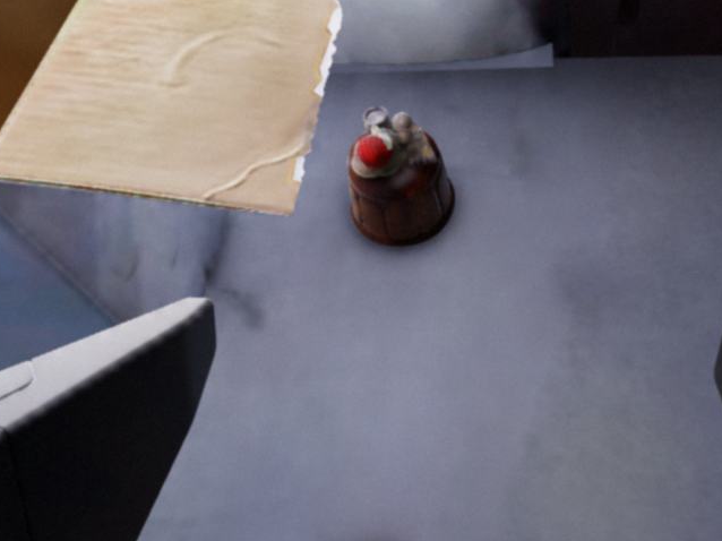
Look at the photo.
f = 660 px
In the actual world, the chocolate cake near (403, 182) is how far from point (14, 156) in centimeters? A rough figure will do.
Close to 18 cm.

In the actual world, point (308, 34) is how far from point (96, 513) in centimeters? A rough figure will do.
Close to 22 cm.

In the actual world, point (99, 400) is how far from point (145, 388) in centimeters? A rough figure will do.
Close to 1 cm.

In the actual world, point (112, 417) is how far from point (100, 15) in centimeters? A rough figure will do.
Close to 23 cm.

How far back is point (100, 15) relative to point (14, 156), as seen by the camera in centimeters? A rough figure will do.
Around 4 cm deeper.

